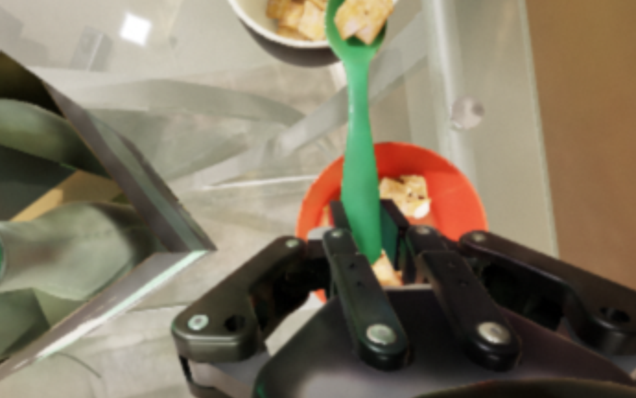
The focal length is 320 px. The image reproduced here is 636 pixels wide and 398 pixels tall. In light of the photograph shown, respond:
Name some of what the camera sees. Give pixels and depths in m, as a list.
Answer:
- green spoon [354,56]: 0.177 m
- cereal square [364,6]: 0.173 m

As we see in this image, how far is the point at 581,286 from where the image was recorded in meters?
0.094

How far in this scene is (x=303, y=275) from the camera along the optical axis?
0.398 feet

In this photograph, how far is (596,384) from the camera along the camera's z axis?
0.038 meters

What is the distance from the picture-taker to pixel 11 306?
5.09 inches

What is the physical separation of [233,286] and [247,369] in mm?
26

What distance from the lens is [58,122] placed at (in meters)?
0.150

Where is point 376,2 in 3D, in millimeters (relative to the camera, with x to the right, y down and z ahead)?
(28, -96, 170)

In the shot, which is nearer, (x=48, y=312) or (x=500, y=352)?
(x=500, y=352)

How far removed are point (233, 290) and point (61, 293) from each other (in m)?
0.089

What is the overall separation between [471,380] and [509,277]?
0.210 ft

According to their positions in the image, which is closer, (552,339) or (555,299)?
(552,339)

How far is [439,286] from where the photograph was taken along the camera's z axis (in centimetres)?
8.9

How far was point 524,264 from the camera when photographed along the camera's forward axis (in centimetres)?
10.6

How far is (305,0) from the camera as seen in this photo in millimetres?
253

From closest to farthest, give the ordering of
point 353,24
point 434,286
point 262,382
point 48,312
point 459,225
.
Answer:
point 262,382 → point 434,286 → point 48,312 → point 353,24 → point 459,225

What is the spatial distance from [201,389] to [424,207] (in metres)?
0.187

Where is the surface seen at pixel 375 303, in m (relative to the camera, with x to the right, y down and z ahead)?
(0.014, 0.028, 0.081)
